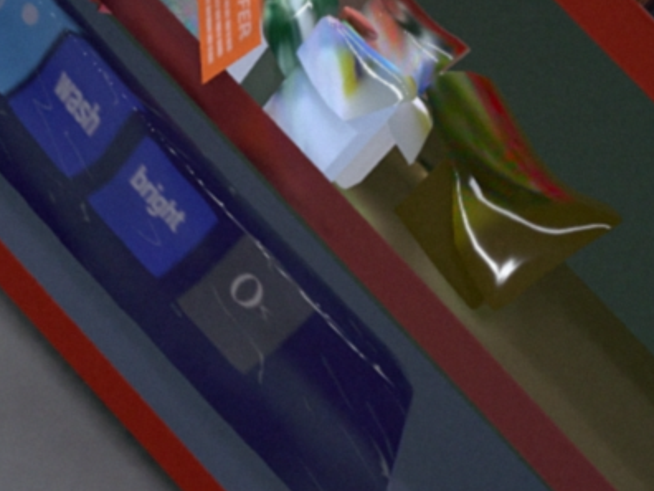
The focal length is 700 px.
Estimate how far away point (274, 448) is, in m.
0.819
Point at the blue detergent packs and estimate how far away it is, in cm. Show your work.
Pixel: (215, 313)
Edges: (115, 302), (237, 190)
Size in pixels = √((237 - 115)² + (302 - 190)²) = 166 px
True size ≈ 20.0 cm
Distance = focal length × true size / size in pixels = 700 × 20.0 / 166 = 84.3 cm
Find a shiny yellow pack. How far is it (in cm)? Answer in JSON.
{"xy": [468, 205], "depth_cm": 83.4}
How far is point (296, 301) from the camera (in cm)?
84.1
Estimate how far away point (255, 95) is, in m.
0.750
